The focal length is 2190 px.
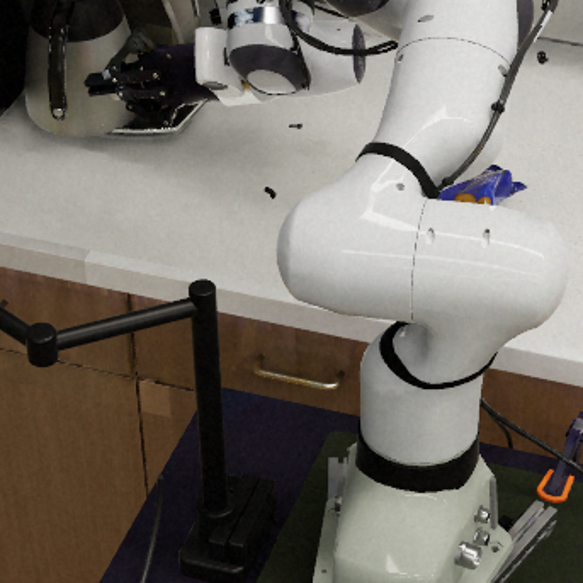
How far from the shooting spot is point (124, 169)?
8.968 feet

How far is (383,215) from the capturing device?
188.1 cm

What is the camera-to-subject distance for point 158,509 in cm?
213.1

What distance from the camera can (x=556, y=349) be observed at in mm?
2449

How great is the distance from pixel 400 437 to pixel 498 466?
0.978 feet

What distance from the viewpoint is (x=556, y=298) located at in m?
1.877

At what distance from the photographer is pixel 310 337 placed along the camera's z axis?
2.592 meters

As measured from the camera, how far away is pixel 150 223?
2646 millimetres

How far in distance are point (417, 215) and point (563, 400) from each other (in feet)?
2.287

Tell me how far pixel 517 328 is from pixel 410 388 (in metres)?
0.118

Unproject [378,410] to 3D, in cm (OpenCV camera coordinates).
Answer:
(7.8, 10.8, 197.9)

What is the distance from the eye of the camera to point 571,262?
256.8 centimetres

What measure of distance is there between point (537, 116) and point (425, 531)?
93.3 centimetres

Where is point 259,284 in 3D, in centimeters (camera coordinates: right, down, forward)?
(-3.8, -0.8, 255.0)

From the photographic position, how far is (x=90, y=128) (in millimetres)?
2758

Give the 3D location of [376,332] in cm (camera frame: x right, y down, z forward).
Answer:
(9.7, 4.7, 250.8)

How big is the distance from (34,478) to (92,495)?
8.3cm

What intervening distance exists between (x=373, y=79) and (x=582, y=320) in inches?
21.56
